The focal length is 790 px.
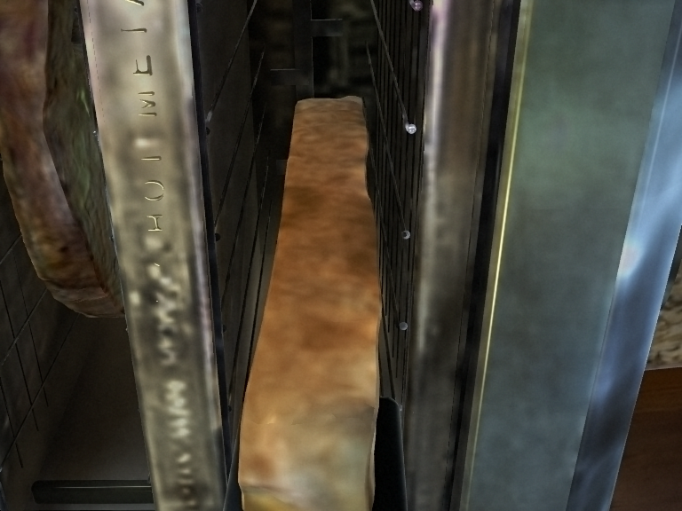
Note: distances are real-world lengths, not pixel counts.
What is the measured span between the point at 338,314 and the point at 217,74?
11.1 centimetres

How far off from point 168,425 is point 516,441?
0.070m

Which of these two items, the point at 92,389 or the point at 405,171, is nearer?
the point at 405,171

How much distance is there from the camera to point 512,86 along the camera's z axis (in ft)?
0.388

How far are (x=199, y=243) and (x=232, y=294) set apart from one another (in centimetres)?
6.9

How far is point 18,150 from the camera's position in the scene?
0.145 meters

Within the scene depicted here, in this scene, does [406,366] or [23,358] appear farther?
[23,358]

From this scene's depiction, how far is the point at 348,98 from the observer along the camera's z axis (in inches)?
5.48

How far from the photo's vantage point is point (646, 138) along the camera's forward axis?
0.391ft

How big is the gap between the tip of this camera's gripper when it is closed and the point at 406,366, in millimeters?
56

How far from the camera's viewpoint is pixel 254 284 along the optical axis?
0.290 meters

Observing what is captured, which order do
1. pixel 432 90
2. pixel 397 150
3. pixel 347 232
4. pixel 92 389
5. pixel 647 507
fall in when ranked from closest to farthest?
pixel 347 232 < pixel 432 90 < pixel 397 150 < pixel 92 389 < pixel 647 507

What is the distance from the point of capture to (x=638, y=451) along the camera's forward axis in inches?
64.17

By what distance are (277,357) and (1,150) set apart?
8.9 cm

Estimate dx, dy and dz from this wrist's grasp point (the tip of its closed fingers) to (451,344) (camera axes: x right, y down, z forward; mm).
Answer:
(24, -9, 46)

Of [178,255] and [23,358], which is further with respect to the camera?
[23,358]

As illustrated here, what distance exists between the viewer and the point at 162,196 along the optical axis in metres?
0.136

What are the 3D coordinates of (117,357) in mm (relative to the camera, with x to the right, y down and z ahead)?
(-75, 34, 264)

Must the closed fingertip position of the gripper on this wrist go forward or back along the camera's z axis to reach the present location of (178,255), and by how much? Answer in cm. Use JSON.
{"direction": "forward", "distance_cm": 3.5}

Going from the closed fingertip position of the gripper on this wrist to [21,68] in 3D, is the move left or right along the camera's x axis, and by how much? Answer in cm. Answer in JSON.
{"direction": "left", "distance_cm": 5.3}

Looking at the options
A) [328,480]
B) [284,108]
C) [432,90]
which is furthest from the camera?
[284,108]

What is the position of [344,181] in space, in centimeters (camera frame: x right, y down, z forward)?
(0.1, -1.0, 11.0)

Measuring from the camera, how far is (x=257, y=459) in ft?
0.256

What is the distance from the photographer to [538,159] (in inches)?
4.79

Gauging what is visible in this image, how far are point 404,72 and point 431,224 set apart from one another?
0.245ft

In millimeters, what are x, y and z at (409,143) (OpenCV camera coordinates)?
(17, -28, 198)

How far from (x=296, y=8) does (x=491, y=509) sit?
0.461 ft
